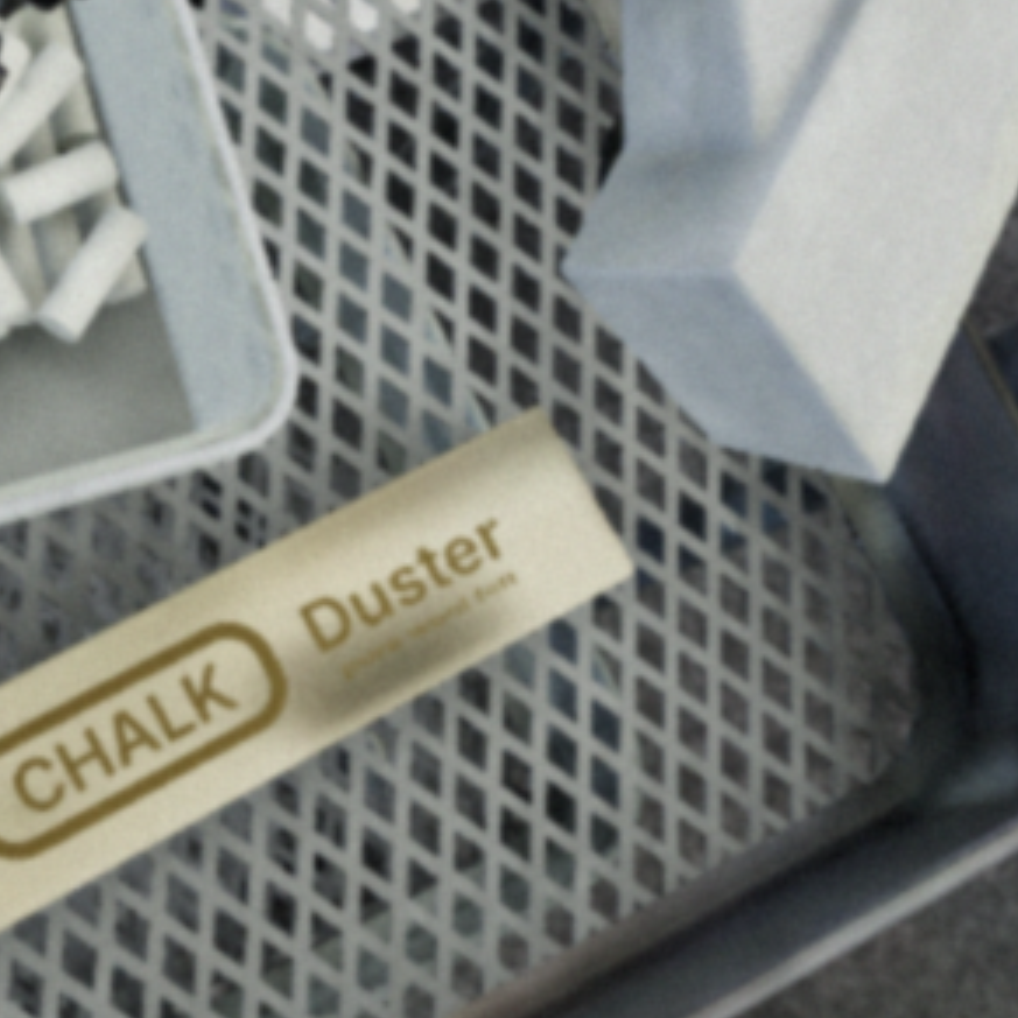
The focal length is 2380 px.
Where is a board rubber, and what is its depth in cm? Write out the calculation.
Location: (271, 683)
Endpoints: (178, 591), (276, 775)
Size in the image = √((276 − 178)² + (775 − 591)²) = 208 px
True size ≈ 3.7 cm
Depth = focal length × true size ÷ size in the image = 2380 × 3.7 ÷ 208 = 42.3 cm
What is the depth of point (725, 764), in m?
1.171
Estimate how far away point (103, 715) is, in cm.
42.1
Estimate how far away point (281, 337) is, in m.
0.433
